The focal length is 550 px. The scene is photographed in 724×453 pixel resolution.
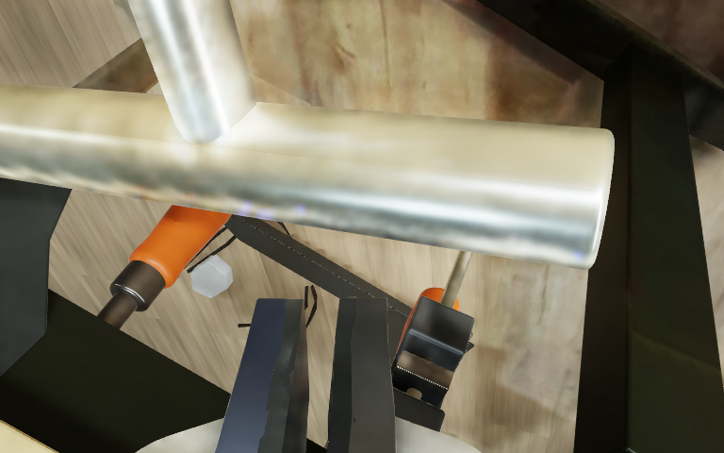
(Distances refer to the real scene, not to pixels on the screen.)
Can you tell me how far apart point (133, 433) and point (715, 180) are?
93.3cm

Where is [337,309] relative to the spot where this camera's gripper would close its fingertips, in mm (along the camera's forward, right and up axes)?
(1352, -60, -198)

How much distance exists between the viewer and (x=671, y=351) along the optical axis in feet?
1.227

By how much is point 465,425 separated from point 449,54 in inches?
44.99

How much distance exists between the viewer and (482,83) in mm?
883

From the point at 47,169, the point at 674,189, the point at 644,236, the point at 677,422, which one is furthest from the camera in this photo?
the point at 674,189

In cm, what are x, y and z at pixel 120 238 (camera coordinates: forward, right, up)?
(158.5, -70.2, -3.4)

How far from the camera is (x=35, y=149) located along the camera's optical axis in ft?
0.199

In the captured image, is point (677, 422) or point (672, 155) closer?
point (677, 422)

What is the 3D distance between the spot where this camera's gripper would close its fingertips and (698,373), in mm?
375

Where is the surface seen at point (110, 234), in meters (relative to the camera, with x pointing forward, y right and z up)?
(1.589, -0.731, -0.023)

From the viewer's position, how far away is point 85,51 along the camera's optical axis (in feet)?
3.745

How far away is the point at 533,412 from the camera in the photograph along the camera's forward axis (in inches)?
56.90

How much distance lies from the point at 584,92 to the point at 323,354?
1.076 m

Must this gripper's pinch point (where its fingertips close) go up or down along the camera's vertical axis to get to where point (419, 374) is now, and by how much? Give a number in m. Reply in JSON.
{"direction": "down", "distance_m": 0.027}

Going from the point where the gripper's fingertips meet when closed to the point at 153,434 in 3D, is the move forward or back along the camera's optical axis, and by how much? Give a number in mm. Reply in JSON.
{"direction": "forward", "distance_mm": 94}

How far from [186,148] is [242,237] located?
1250mm

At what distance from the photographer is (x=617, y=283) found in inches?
16.27

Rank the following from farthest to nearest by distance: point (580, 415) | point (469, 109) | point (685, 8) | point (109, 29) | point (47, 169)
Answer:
point (109, 29) > point (469, 109) > point (685, 8) > point (580, 415) > point (47, 169)

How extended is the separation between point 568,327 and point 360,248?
48.6cm

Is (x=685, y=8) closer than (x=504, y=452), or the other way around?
(x=685, y=8)

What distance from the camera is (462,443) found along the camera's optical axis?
63 millimetres

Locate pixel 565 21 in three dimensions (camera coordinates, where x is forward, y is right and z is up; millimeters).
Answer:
(715, 266, 268)

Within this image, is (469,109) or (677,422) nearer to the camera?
(677,422)

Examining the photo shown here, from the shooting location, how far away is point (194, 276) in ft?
4.974

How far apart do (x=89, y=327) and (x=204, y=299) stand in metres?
1.514

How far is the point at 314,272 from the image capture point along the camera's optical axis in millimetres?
1266
